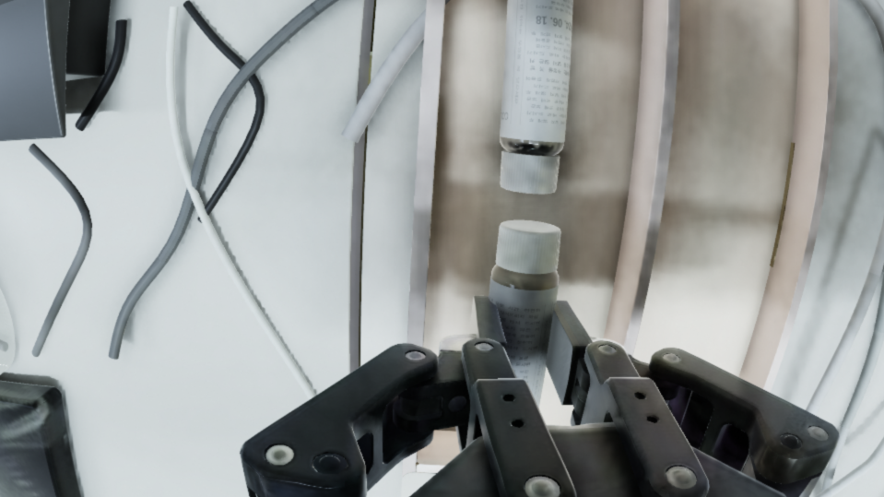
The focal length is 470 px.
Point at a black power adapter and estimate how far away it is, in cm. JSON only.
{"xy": [38, 467], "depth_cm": 21.3}
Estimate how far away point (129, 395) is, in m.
0.22
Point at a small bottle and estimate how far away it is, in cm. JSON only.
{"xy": [527, 37], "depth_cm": 15.0}
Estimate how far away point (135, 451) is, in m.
0.23
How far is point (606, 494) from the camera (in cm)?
7.1
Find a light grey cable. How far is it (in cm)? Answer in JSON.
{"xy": [866, 376], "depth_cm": 20.5}
